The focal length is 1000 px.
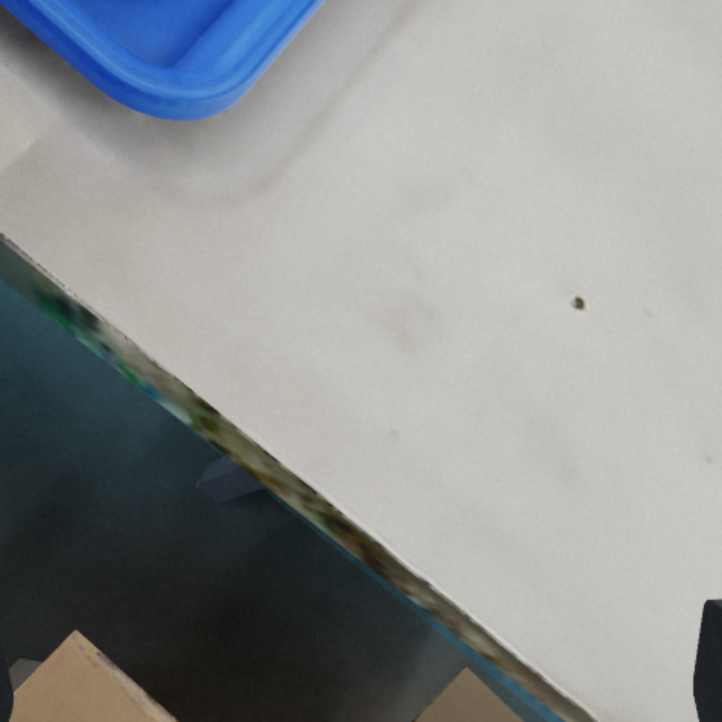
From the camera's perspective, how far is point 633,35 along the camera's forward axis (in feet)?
1.318

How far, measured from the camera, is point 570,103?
378 millimetres

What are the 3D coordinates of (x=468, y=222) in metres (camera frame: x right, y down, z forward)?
(0.037, -0.046, 0.343)

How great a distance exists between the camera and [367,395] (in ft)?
1.017

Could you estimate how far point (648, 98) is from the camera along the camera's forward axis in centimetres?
39.8

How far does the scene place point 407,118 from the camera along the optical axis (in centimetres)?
34.2

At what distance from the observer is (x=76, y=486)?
96.8 centimetres

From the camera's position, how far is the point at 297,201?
0.315m

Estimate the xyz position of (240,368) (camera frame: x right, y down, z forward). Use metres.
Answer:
(-0.034, 0.003, 0.293)

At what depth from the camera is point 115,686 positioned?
51.1 centimetres

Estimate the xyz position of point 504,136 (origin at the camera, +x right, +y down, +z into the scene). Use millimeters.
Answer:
(51, -78, 359)

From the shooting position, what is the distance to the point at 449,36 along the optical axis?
358mm
